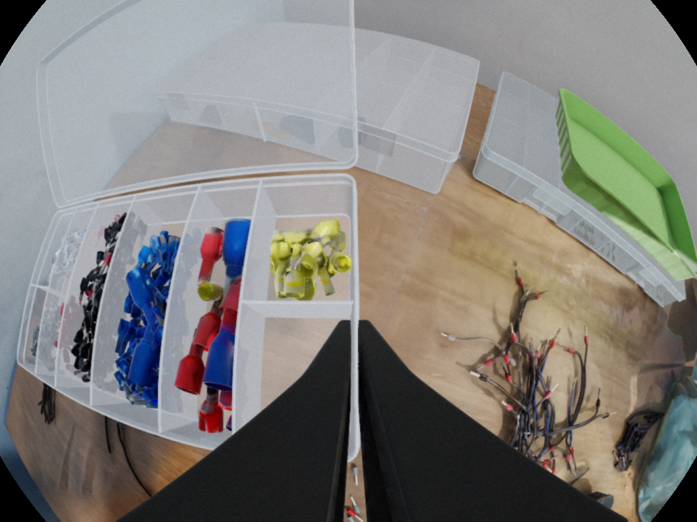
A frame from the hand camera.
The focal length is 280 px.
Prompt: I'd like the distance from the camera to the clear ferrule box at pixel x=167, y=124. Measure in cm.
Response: Around 10.1 cm

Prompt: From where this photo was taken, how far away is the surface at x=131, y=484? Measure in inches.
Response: Around 4.9 in

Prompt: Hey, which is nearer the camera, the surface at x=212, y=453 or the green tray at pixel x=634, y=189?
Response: The surface at x=212, y=453

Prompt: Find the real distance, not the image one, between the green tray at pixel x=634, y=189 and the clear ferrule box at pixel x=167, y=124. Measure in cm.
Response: Around 45.8 cm

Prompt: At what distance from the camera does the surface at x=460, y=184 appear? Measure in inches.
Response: Around 9.5 in

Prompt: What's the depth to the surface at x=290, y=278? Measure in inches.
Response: Around 3.8 in

